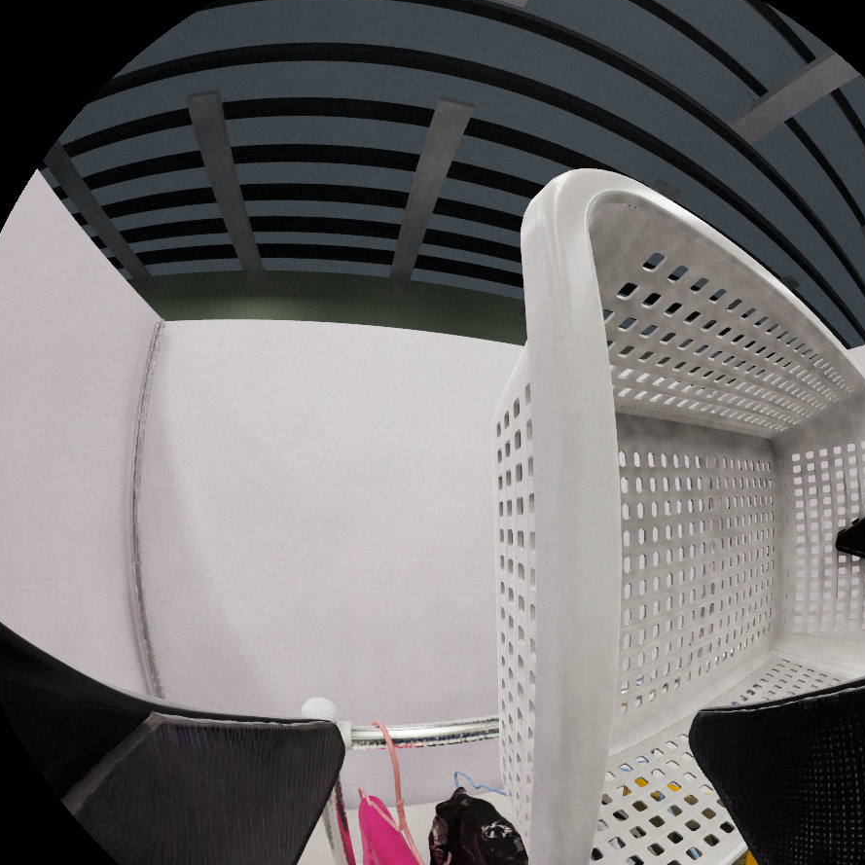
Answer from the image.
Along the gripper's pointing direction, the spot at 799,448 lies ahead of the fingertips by 19.0 centimetres.
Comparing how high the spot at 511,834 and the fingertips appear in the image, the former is lower.
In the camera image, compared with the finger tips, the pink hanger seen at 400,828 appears lower.
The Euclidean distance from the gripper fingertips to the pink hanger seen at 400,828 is 26.1 centimetres.
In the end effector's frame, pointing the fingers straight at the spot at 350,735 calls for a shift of 10.4 centimetres left and 14.4 centimetres down.
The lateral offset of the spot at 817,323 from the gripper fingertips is 15.2 centimetres right.
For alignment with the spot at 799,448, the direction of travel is right.
